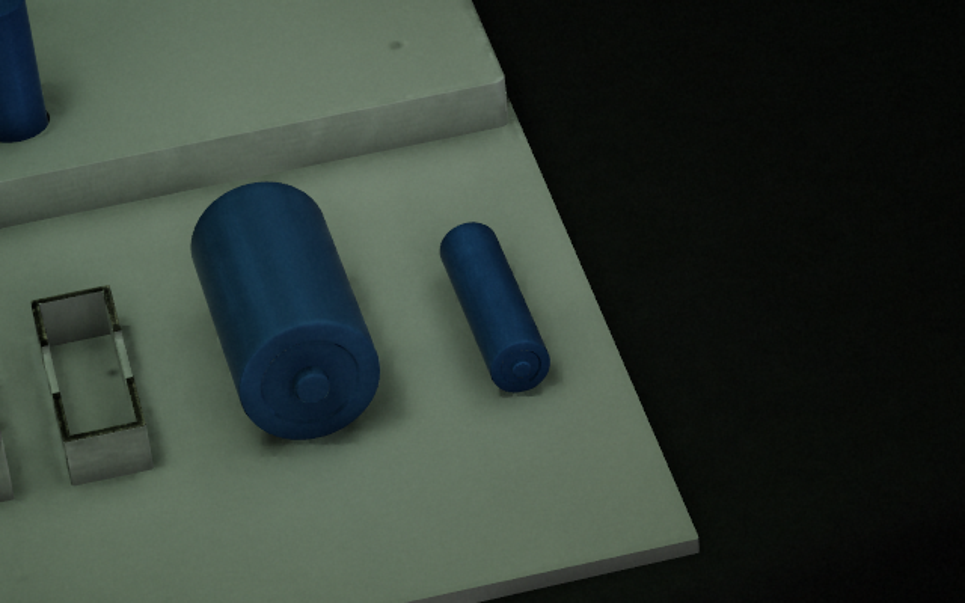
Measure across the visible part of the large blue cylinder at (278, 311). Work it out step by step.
Actual span ≈ 3.2 cm
Edges: (217, 333), (350, 287)
Apparent span = √((350 − 217)² + (333 − 287)²) = 141 px
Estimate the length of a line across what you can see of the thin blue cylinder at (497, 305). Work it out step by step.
Actual span ≈ 1.4 cm
Edges: (466, 319), (523, 295)
Apparent span = √((523 − 466)² + (319 − 295)²) = 62 px
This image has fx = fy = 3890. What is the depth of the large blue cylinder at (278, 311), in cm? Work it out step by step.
Depth = focal length × actual span ÷ apparent span = 3890 × 3.2 ÷ 141 = 88.3 cm
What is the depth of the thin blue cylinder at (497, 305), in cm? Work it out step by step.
Depth = focal length × actual span ÷ apparent span = 3890 × 1.4 ÷ 62 = 87.8 cm
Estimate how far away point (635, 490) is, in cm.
85.4
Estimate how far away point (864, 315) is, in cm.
90.8
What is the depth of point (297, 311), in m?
0.862
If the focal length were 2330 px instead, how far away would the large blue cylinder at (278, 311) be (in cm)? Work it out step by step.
Depth = focal length × actual span ÷ apparent span = 2330 × 3.2 ÷ 141 = 52.9 cm
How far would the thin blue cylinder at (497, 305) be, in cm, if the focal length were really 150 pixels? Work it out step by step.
Depth = focal length × actual span ÷ apparent span = 150 × 1.4 ÷ 62 = 3.4 cm
